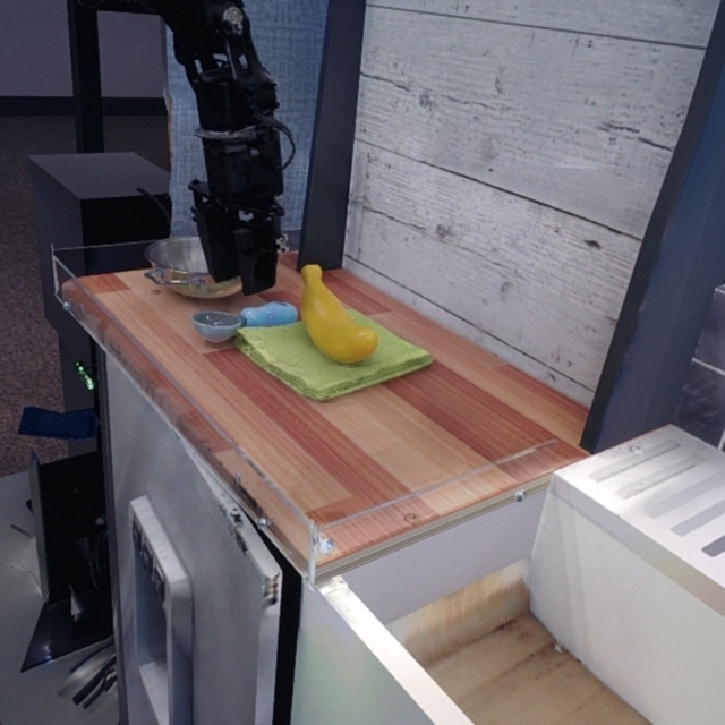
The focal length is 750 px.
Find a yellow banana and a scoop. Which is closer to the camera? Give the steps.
Yellow banana: at (343, 335), depth ≈ 49.3 cm
Scoop: at (218, 322), depth ≈ 54.6 cm
Comparison: 49.3 < 54.6
Closer: yellow banana
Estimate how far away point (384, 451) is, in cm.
43.0
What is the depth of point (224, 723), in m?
0.442
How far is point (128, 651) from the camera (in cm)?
71.3
